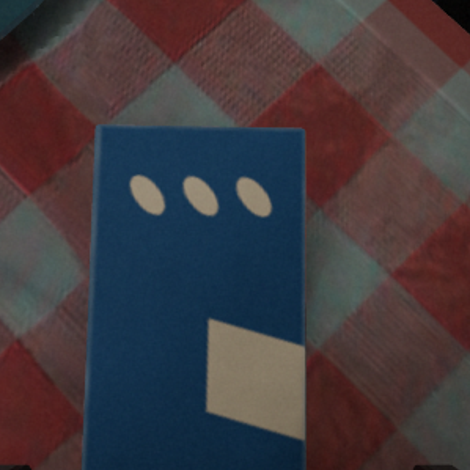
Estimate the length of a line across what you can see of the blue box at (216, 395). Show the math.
Real span ≈ 4.0 cm
Opposite edges: (85, 393), (306, 397)
Span in the image = √((306 - 85)² + (397 - 393)²) = 221 px
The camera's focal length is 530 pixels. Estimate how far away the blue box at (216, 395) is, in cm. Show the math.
Distance from the camera = focal length · real span / span in the image = 530 · 4.0 / 221 = 9.6 cm
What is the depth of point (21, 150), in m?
0.162
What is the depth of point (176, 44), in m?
0.167
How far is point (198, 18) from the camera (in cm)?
16.8
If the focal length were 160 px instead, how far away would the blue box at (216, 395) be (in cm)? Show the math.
Distance from the camera = focal length · real span / span in the image = 160 · 4.0 / 221 = 2.9 cm
